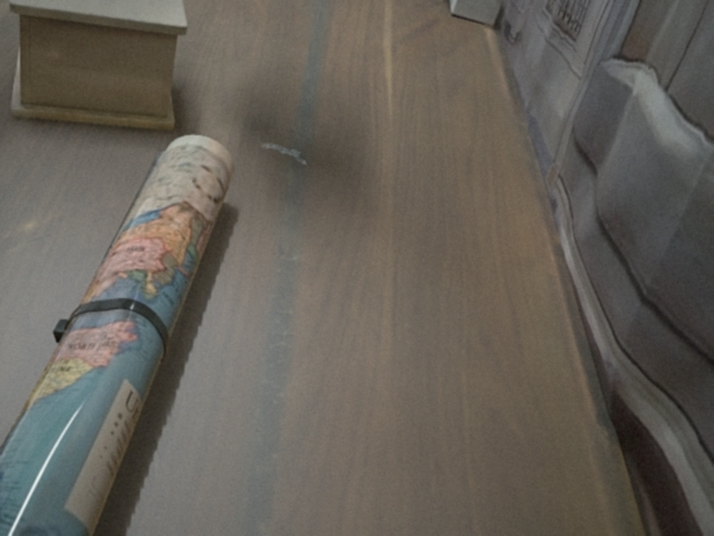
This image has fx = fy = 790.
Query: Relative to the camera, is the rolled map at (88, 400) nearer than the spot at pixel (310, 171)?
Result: Yep.
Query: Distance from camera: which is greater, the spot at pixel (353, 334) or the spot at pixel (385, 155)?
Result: spot at pixel (385, 155)
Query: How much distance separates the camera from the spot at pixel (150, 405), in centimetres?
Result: 52.8
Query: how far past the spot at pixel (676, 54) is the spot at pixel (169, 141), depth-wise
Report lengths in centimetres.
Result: 16.7
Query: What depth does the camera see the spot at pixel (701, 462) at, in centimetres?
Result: 53.0
